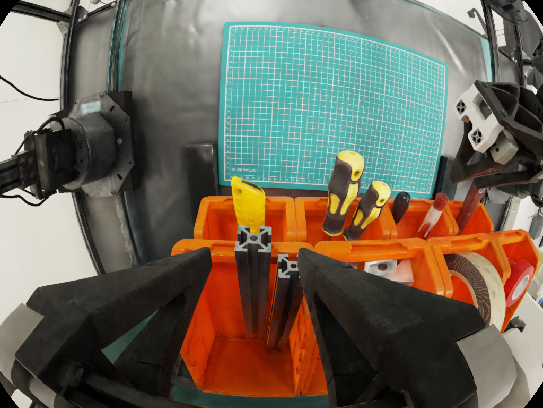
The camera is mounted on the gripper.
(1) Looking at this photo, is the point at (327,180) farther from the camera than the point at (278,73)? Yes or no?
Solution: Yes.
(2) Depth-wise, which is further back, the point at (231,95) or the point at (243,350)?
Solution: Looks like the point at (231,95).
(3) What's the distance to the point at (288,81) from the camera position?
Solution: Depth: 333 millimeters.
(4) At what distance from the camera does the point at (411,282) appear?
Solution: Its depth is about 156 millimeters.
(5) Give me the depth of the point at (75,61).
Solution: Roughly 294 millimeters from the viewpoint.
